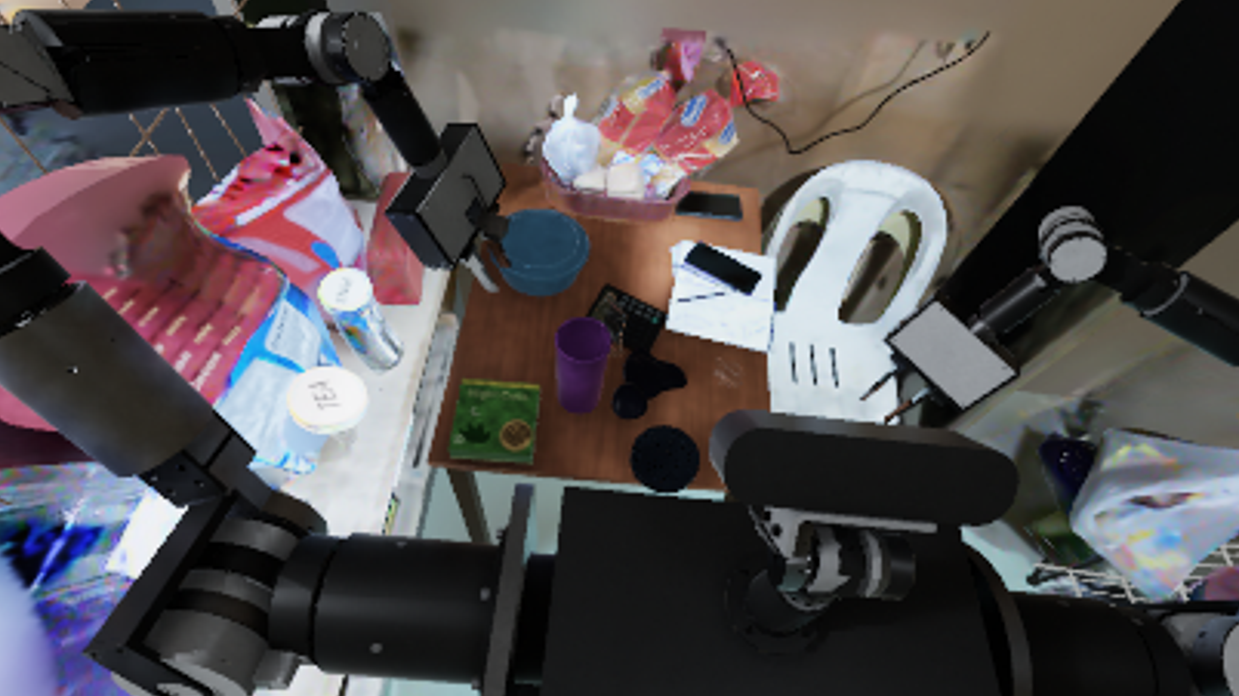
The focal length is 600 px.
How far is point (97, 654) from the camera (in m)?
0.42
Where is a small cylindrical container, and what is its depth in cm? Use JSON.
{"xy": [383, 343], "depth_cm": 77.4}
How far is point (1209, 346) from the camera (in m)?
0.69
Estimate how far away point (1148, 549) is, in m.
1.34
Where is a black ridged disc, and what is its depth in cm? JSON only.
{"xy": [673, 451], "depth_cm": 102.8}
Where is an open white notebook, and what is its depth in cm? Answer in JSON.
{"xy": [704, 318], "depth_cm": 120.1}
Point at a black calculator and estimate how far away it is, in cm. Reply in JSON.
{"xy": [639, 334], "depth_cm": 115.7}
